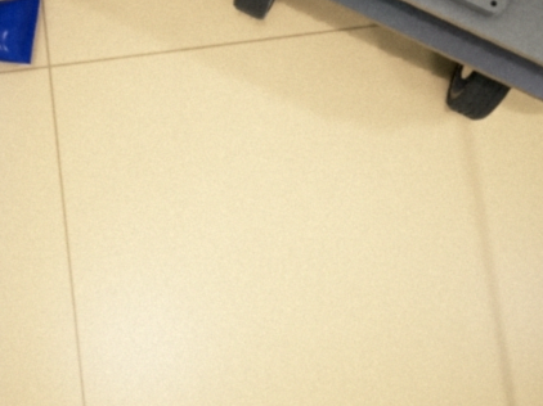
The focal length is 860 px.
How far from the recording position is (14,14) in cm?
110.0

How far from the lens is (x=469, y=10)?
85.3 centimetres

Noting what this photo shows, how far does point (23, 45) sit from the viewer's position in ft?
3.664

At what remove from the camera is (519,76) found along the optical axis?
3.082ft

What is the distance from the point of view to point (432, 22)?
0.936 m

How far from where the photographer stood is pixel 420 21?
0.934 meters
